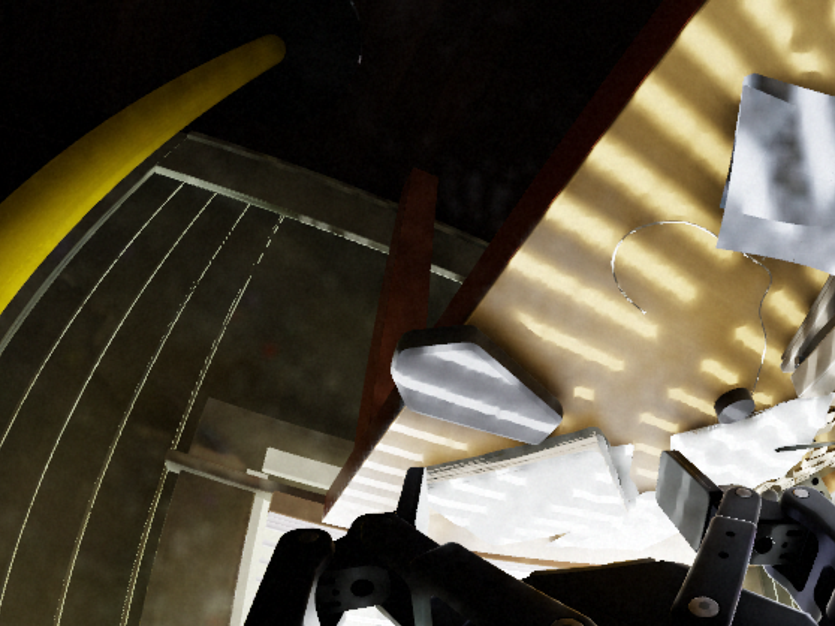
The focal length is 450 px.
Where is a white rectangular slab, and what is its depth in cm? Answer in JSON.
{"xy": [572, 465], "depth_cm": 31.7}
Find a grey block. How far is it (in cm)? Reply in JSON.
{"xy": [499, 391], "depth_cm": 25.3}
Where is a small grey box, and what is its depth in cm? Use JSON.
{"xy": [817, 360], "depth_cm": 21.3}
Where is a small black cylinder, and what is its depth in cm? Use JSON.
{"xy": [728, 412], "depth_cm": 28.3}
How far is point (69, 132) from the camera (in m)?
0.627
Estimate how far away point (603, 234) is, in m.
0.194
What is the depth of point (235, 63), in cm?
49.7
